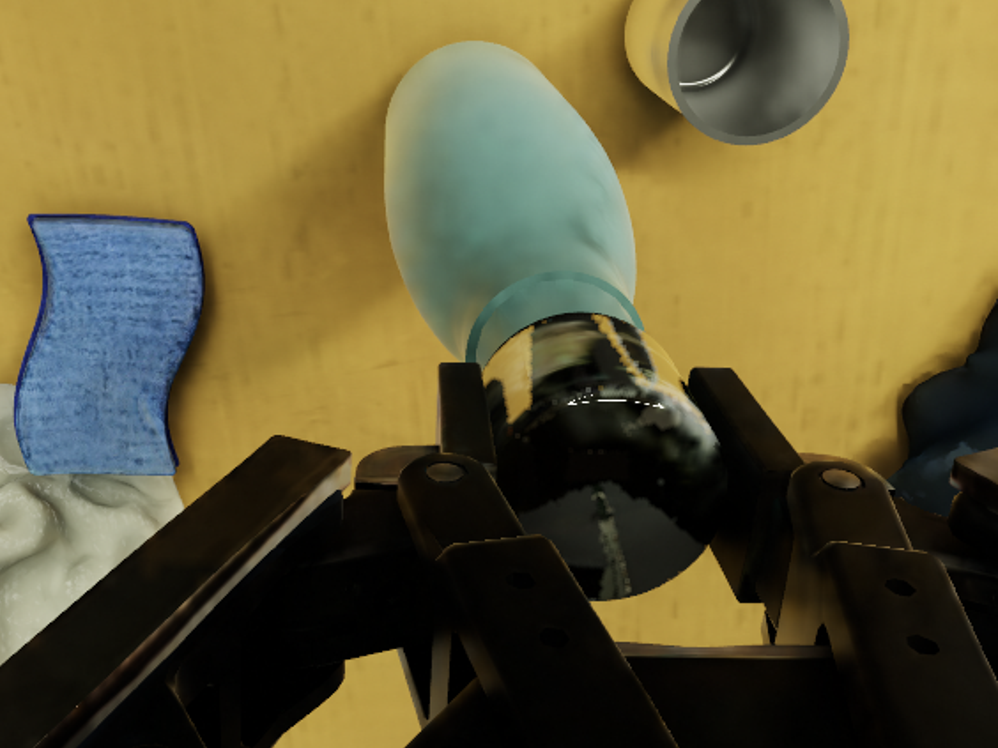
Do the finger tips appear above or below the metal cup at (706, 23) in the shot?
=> Below.
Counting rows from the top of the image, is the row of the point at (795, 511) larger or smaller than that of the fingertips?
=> Larger.
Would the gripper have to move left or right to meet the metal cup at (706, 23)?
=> Right.
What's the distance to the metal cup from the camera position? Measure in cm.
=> Around 39.1 centimetres.
